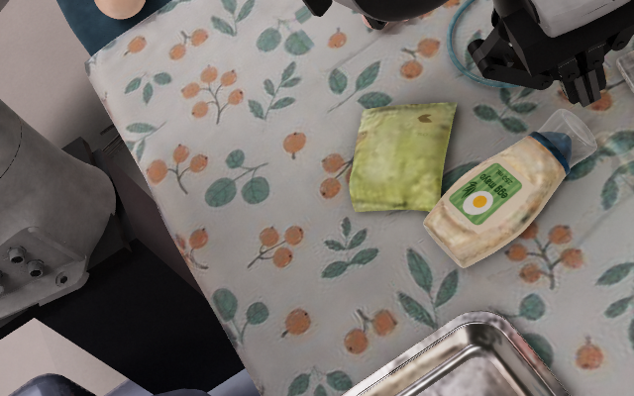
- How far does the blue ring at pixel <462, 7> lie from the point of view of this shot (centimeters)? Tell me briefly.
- Approximately 97.9 cm.
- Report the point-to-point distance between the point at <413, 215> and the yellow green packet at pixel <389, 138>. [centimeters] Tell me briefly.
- Straight line: 8.2 cm.
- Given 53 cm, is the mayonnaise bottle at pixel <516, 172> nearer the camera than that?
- no
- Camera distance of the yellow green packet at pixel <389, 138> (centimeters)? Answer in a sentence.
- Its depth is about 92.0 cm.
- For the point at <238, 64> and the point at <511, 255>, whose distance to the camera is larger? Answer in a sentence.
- The more distant is the point at <238, 64>.
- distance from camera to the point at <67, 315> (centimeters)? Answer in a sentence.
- I'd estimate 104.1 cm.
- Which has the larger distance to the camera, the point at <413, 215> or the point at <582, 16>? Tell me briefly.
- Farther: the point at <413, 215>
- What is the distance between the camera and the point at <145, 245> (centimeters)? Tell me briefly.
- 101.4 cm or so.
